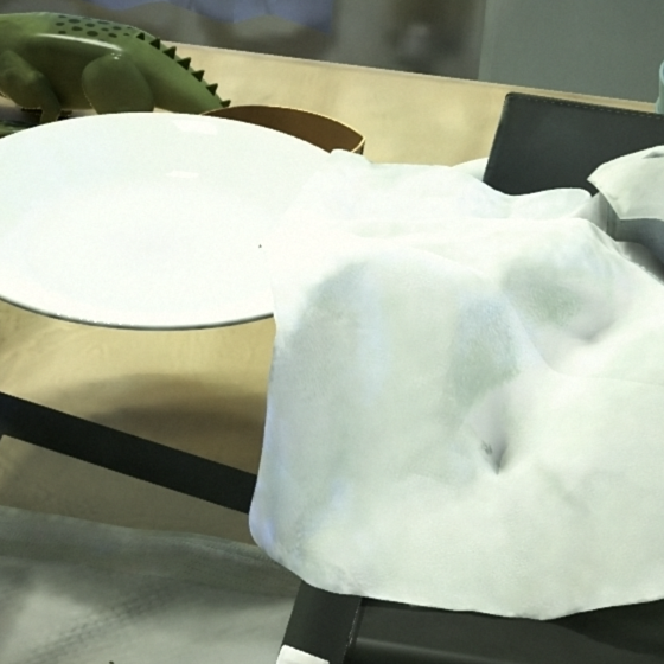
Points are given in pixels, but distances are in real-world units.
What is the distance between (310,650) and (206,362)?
26.3 cm

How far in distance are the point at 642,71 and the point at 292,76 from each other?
0.861 m

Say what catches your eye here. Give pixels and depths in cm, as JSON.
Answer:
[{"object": "white towel", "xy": [461, 459], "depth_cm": 82.4}]

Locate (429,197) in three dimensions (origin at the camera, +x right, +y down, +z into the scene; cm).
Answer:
(3.1, -4.3, 98.2)

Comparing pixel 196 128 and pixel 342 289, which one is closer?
pixel 342 289

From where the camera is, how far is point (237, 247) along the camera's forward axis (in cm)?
118.8

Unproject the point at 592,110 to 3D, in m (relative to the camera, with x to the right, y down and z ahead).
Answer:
(0.090, -0.076, 1.072)

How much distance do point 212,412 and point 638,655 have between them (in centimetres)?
51.9

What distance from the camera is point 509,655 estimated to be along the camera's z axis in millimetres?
773

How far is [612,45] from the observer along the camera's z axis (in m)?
2.397

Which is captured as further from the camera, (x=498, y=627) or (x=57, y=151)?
(x=57, y=151)

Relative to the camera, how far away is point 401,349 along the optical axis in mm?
829

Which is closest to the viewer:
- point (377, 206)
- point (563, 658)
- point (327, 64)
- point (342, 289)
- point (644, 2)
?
point (563, 658)

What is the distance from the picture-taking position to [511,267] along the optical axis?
0.854 meters

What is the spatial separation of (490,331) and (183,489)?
12.59 inches

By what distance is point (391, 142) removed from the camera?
5.000 ft

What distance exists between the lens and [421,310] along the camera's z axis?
0.835m

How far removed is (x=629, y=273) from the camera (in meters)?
0.869
